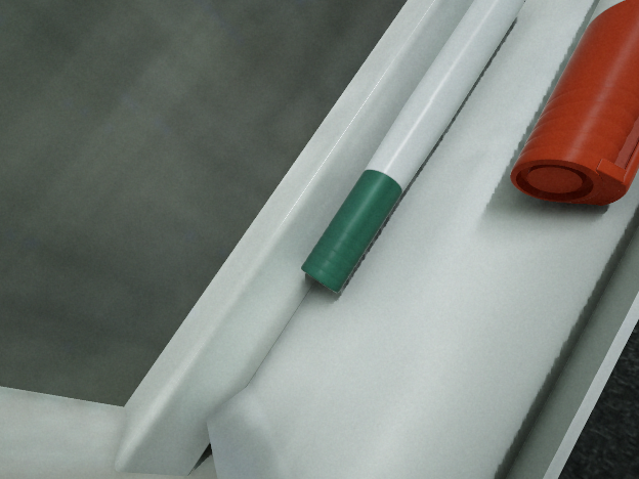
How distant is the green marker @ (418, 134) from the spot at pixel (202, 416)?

roughly 4.9 in

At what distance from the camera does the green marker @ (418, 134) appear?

roughly 3.6 in

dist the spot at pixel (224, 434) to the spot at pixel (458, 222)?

roughly 3.9 in

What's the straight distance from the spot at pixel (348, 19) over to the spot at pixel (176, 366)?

roughly 19.8 in

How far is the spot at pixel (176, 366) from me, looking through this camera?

roughly 3.4 in

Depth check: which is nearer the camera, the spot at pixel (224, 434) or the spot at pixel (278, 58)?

the spot at pixel (224, 434)

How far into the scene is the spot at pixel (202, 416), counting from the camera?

roughly 3.6 in

